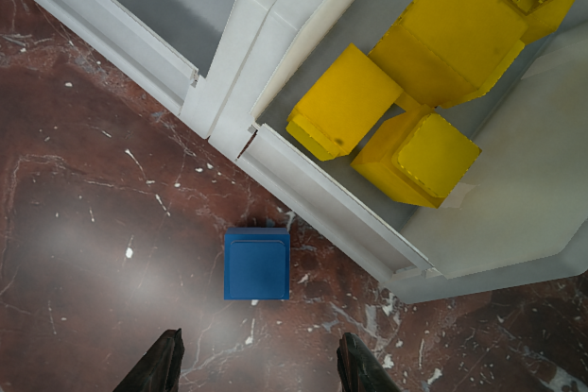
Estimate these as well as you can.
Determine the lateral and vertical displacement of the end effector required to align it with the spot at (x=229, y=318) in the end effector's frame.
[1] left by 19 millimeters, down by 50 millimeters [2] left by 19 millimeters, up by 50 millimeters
1
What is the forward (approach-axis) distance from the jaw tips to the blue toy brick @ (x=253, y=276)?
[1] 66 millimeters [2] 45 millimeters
2
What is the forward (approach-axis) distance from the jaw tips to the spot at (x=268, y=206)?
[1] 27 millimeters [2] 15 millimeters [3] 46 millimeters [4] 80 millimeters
4
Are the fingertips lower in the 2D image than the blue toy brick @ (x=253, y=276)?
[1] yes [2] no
1
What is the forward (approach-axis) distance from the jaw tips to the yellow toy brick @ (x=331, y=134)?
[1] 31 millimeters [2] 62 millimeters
2
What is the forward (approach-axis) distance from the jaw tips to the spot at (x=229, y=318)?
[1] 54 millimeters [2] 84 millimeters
1
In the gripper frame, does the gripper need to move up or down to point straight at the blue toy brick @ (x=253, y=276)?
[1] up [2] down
2
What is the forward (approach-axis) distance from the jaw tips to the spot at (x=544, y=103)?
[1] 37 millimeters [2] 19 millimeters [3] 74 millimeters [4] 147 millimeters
3
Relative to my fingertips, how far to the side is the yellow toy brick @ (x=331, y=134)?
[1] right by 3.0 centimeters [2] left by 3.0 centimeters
1
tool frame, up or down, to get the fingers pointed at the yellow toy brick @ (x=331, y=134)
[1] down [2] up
2
